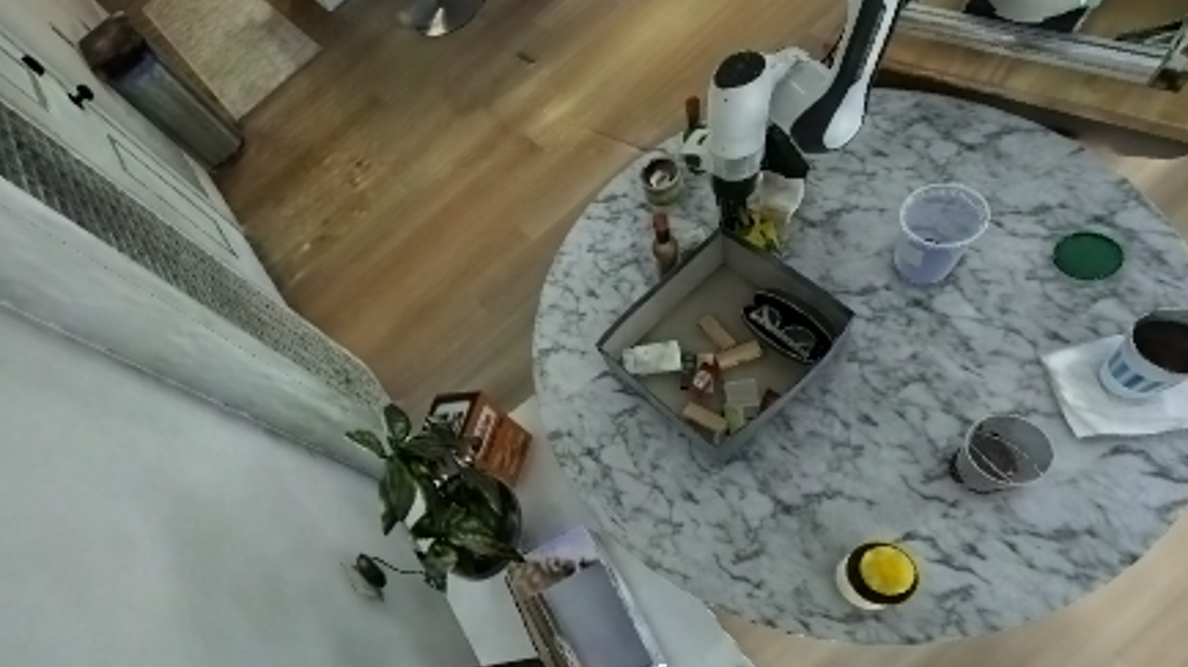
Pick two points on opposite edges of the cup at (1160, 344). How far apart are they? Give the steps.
True span: about 9.7 cm
Opposite edges: (1149, 312), (1175, 383)
Apparent span = sqrt((1175 - 1149)^2 + (383 - 312)^2) = 76 px
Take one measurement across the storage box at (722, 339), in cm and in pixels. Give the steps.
True span: about 32.5 cm
Opposite edges: (654, 408), (793, 269)
Apparent span = sqrt((793 - 654)^2 + (408 - 269)^2) = 197 px
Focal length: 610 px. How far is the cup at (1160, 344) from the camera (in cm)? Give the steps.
Distance = focal length * true span / apparent span = 610 * 9.7 / 76 = 77.9 cm
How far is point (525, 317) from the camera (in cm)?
217.0
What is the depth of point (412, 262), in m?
2.451
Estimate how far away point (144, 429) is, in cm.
103.9
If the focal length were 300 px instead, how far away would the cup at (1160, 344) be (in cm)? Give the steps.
Distance = focal length * true span / apparent span = 300 * 9.7 / 76 = 38.3 cm
